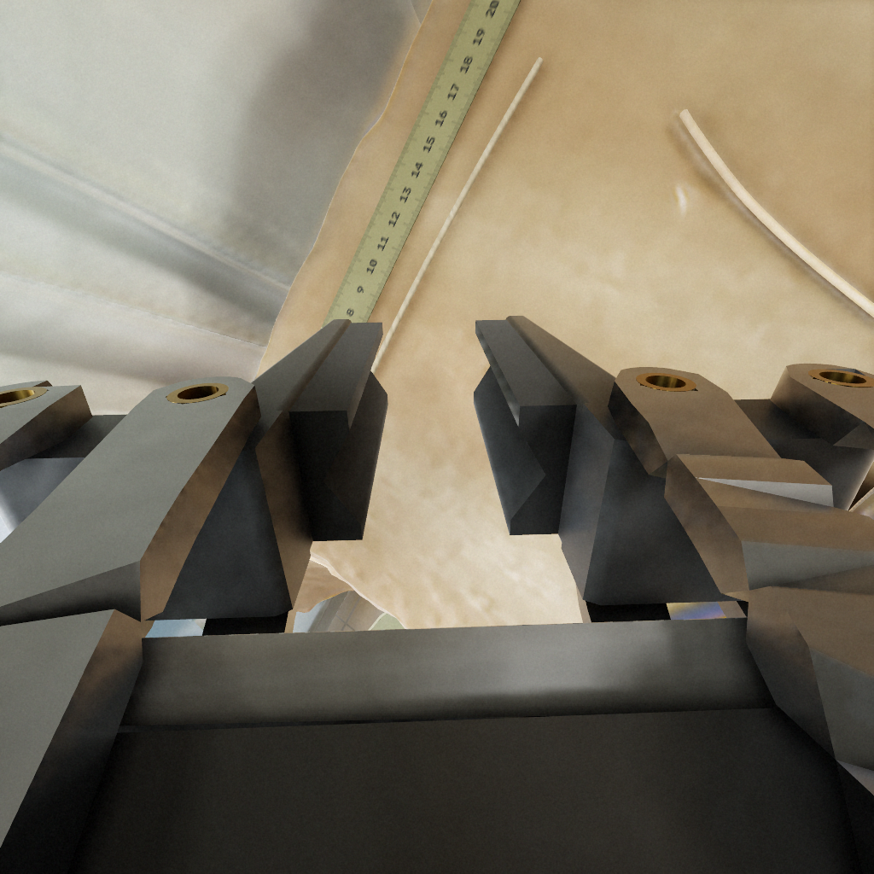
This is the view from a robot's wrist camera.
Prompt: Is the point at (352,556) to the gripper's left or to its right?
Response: left

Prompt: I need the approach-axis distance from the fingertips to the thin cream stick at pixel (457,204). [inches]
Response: roughly 3in

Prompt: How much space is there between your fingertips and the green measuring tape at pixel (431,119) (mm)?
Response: roughly 118mm

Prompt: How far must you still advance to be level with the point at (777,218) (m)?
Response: roughly 0.04m

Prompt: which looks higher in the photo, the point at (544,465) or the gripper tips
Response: the gripper tips

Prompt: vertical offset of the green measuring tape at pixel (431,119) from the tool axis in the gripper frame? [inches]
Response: 3in up

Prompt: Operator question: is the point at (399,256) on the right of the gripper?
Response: no

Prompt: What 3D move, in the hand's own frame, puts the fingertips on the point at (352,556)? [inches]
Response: 1in left, then 4in down, then 1in forward

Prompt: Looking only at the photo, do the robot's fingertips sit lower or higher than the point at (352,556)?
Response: higher

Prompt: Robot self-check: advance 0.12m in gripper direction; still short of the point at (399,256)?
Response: no

